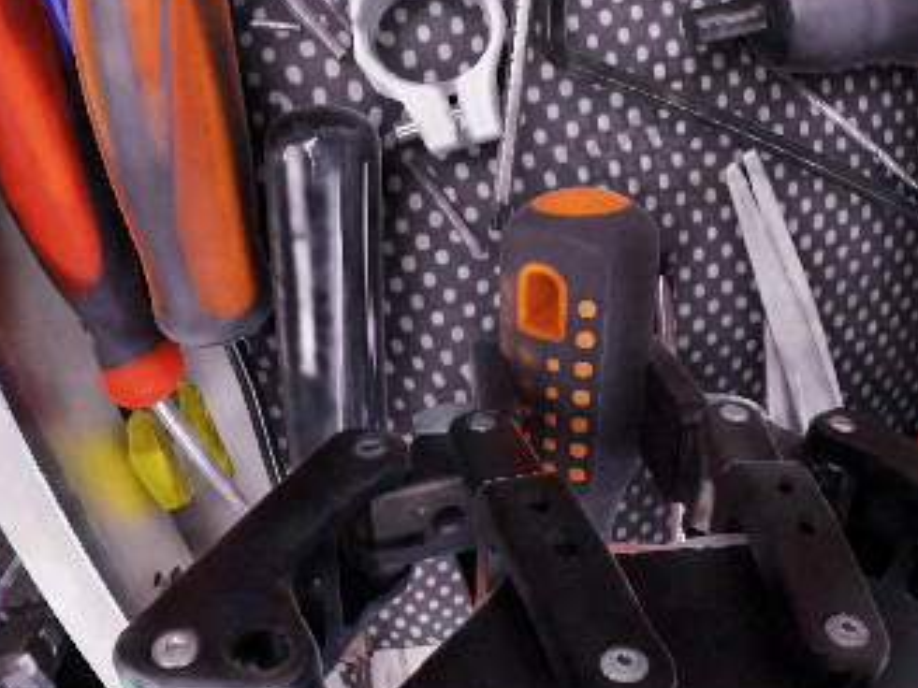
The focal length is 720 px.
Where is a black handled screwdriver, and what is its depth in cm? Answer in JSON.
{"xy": [343, 268], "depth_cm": 13.7}
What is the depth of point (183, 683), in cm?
6.6
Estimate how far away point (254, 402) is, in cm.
16.0
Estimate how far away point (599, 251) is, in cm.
12.4
